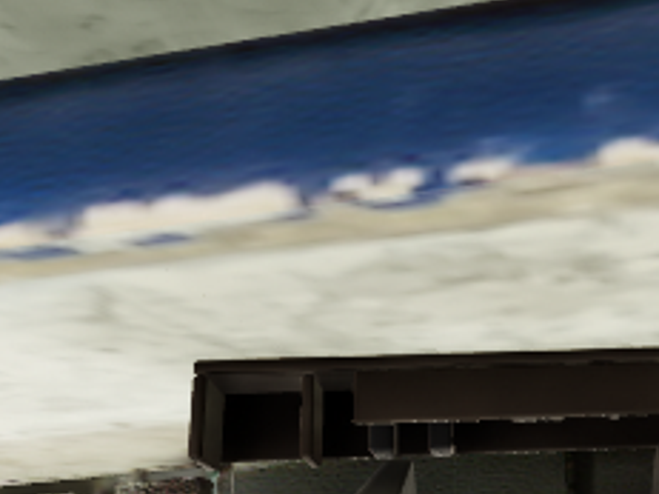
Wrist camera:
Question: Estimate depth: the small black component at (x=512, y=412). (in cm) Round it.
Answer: 10

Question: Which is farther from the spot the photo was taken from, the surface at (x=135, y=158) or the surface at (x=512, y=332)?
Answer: surface at (x=512, y=332)

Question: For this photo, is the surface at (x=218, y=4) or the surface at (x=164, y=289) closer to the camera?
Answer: surface at (x=164, y=289)

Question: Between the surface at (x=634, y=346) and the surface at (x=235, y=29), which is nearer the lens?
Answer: surface at (x=634, y=346)

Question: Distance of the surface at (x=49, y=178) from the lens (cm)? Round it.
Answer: 8

